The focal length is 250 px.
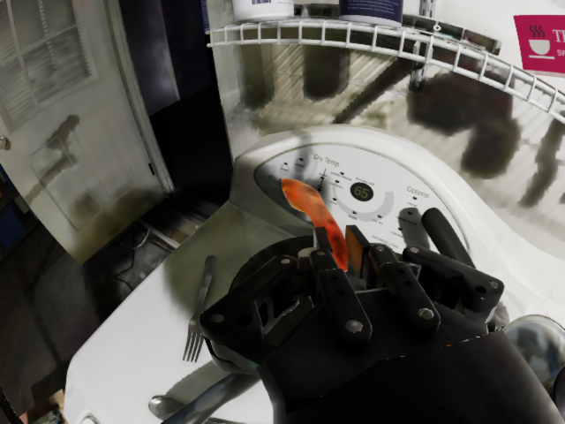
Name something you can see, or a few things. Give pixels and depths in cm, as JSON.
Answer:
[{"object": "fork", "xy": [210, 269], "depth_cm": 35.2}]

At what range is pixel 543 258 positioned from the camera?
0.24m

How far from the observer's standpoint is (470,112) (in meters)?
0.39

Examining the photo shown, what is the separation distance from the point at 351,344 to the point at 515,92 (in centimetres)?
23.8

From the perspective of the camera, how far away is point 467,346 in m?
0.03

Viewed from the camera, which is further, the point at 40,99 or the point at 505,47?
the point at 40,99

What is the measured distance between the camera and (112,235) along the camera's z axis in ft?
4.33

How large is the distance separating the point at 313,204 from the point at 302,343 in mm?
131

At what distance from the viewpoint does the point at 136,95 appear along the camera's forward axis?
109.9cm

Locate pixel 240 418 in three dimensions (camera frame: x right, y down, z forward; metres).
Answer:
(-0.048, 0.236, 0.209)

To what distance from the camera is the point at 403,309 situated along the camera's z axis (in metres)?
0.07

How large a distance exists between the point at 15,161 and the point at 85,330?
106.8cm

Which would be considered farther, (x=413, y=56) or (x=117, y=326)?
(x=117, y=326)

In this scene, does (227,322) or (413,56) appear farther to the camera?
(413,56)

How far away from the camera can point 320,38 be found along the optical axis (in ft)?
1.51

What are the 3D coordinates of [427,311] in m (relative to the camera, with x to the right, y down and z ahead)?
(0.048, 0.033, 0.067)

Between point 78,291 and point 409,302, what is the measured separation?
1970mm

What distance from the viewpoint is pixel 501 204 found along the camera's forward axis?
1.488 ft
